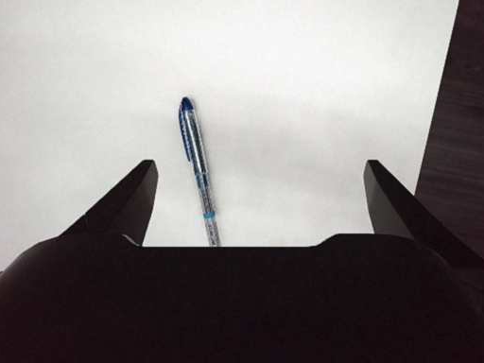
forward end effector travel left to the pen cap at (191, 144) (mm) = 108
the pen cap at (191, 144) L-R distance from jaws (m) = left 0.060
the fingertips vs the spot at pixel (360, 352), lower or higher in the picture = higher
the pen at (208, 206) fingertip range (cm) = 16.0
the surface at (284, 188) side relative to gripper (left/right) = right
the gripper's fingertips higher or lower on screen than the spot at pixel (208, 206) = higher
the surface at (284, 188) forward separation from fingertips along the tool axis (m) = 0.095
